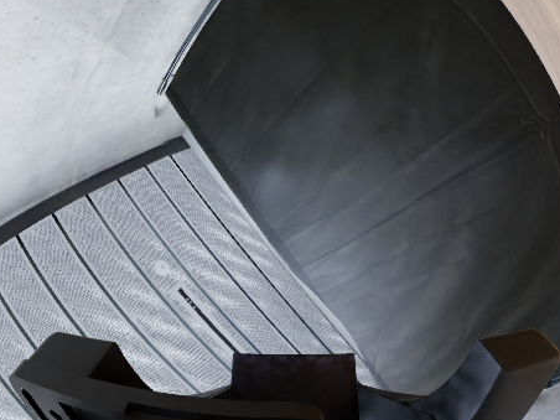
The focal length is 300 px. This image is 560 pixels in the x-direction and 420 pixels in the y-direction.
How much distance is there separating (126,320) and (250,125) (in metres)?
0.942

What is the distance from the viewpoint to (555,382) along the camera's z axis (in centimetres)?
52.4

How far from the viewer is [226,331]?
1.377 meters

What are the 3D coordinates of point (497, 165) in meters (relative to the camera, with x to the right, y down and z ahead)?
(0.456, -0.107, 0.504)

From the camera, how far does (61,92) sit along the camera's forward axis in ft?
2.276

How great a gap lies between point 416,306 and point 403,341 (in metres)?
0.148

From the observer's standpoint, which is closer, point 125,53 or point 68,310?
point 125,53

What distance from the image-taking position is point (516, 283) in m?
0.564

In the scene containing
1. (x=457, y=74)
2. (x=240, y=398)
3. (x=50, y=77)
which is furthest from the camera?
(x=50, y=77)

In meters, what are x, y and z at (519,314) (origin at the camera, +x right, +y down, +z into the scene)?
(0.662, 0.272, 0.588)

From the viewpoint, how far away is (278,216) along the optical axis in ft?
2.848

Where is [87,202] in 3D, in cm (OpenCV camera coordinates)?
(-91.1, -5.7, 119.8)

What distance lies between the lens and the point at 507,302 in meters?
0.587

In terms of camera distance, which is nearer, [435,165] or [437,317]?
[435,165]

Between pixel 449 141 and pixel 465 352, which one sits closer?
pixel 449 141

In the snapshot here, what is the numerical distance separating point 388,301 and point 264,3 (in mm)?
889

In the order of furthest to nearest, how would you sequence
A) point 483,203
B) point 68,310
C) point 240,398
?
1. point 68,310
2. point 483,203
3. point 240,398

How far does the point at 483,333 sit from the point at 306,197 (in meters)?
0.650

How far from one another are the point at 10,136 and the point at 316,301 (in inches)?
74.42

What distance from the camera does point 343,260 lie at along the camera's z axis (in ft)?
2.619

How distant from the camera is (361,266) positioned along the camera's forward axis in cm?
77.9

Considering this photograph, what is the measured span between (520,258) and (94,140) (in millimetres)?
1542

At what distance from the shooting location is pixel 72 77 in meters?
0.684
